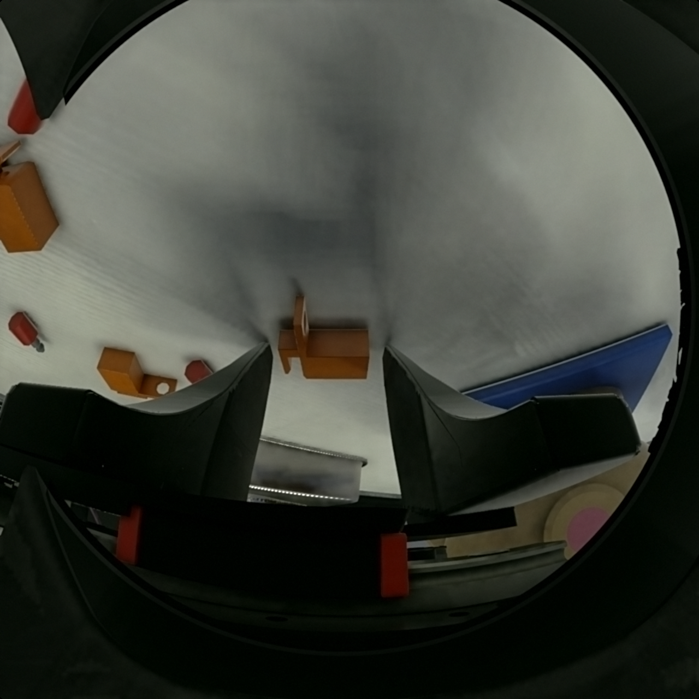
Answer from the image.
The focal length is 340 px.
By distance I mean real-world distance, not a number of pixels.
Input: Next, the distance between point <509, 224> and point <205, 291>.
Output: 11.2 centimetres
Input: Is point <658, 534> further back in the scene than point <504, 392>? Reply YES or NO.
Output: NO
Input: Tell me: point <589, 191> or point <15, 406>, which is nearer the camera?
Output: point <15, 406>
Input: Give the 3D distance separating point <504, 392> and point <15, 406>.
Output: 20.6 centimetres
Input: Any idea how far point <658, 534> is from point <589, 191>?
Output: 11.0 centimetres
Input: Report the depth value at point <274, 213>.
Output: 9.4 centimetres
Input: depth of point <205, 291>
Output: 12.3 centimetres
